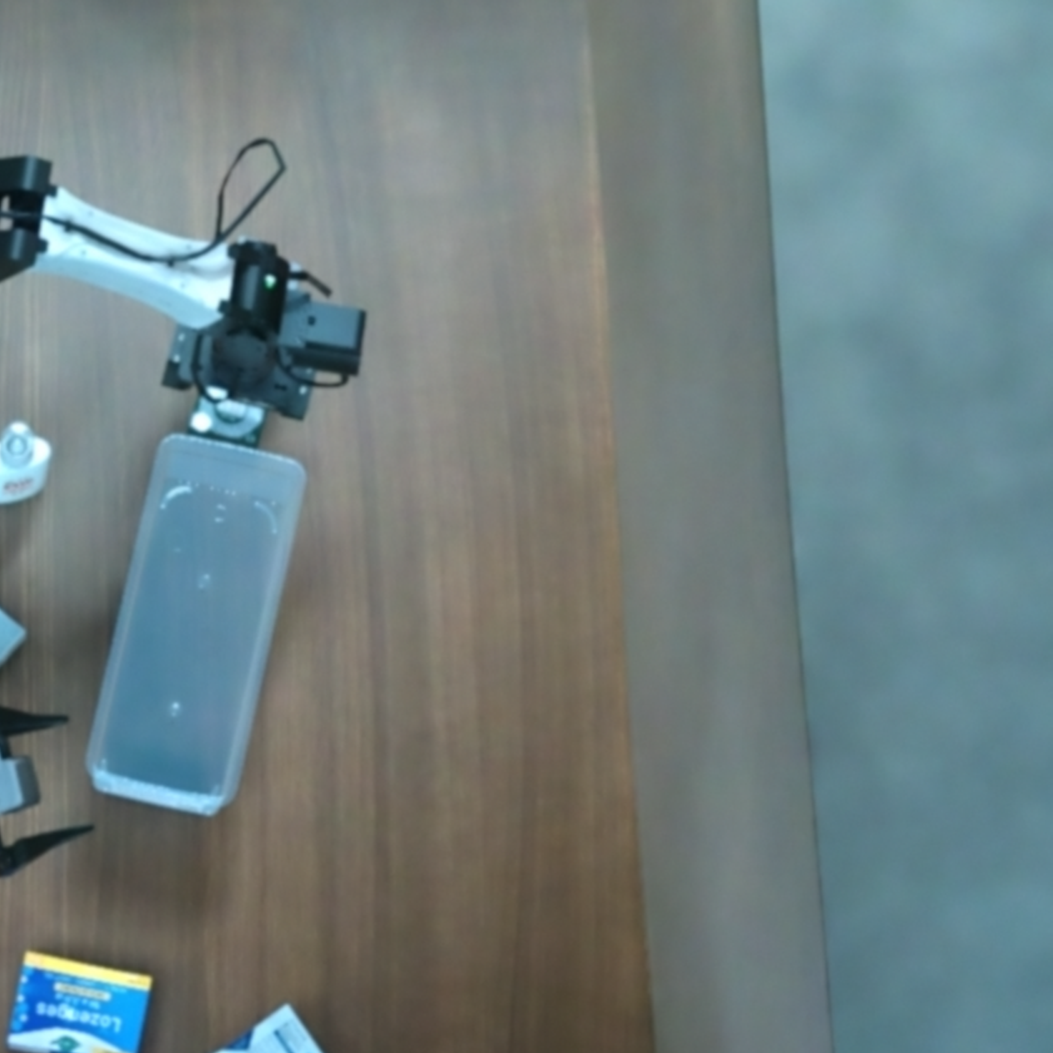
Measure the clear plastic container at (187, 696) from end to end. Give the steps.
True span ~ 32.7 cm
Edge pixels: (154, 803), (235, 446)
Span in the image = sqrt((235 - 154)**2 + (803 - 446)**2) = 366 px
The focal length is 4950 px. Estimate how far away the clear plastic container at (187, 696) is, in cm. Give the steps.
Distance = focal length * true span / span in the image = 4950 * 32.7 / 366 = 442.3 cm
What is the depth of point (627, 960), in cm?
430.5
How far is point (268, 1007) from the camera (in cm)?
425.7
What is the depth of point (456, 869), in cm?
431.1
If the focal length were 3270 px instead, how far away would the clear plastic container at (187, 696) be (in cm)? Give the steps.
Distance = focal length * true span / span in the image = 3270 * 32.7 / 366 = 292.2 cm
